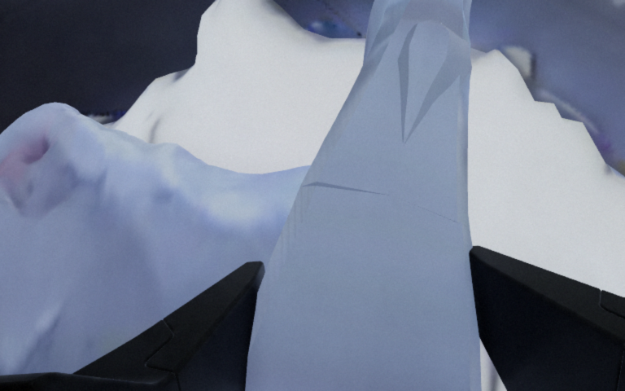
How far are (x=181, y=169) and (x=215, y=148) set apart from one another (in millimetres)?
32

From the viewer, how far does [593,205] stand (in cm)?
22.3

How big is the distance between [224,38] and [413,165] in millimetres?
158

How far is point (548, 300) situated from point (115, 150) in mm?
199

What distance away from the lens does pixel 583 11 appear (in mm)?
250

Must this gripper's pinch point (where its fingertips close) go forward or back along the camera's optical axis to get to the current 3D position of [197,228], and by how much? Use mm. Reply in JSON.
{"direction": "forward", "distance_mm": 86}

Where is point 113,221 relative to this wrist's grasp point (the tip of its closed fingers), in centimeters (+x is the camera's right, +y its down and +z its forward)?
(-10.5, -0.8, 9.8)

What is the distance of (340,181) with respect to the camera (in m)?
0.098

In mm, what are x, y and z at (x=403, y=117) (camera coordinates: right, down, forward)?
(21, -18, 102)

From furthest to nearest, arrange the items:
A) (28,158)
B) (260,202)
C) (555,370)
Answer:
1. (28,158)
2. (260,202)
3. (555,370)

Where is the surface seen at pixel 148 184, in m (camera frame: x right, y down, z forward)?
(-0.076, -0.005, 0.205)

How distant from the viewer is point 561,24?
26.0 centimetres

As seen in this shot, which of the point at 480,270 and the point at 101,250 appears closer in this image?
the point at 480,270

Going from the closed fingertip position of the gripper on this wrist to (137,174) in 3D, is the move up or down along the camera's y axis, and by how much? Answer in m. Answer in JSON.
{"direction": "up", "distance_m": 0.029}

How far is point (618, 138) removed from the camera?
249 mm

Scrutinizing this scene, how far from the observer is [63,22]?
31.1 centimetres

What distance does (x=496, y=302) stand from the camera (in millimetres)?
87

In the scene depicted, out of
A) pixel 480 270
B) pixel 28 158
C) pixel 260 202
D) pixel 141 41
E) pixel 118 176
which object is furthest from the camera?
pixel 141 41

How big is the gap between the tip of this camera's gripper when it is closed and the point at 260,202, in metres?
0.089

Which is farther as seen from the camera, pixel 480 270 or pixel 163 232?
pixel 163 232

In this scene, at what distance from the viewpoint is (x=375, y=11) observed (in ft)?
0.448

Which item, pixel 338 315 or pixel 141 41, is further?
pixel 141 41

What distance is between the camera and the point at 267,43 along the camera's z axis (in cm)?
22.7

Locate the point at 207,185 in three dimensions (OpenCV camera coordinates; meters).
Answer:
(-0.046, -0.005, 0.197)

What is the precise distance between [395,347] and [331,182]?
0.120 feet

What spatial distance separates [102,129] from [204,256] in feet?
0.304

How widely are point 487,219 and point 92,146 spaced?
0.206 metres
